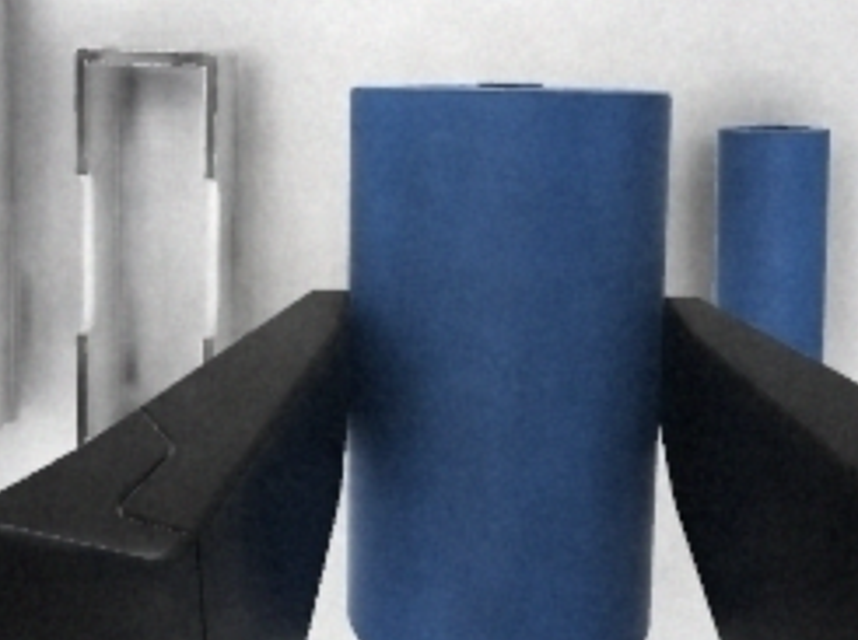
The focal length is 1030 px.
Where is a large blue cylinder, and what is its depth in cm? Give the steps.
Pixel: (443, 512)
Edges: (351, 386), (658, 393)
Size in pixels = √((658 - 351)² + (393 - 386)²) = 307 px
Physical size ≈ 3.0 cm
Depth = focal length · physical size / size in pixels = 1030 · 3.0 / 307 = 10.1 cm
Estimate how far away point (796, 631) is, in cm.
7.6
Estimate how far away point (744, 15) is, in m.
0.147
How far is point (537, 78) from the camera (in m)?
0.147
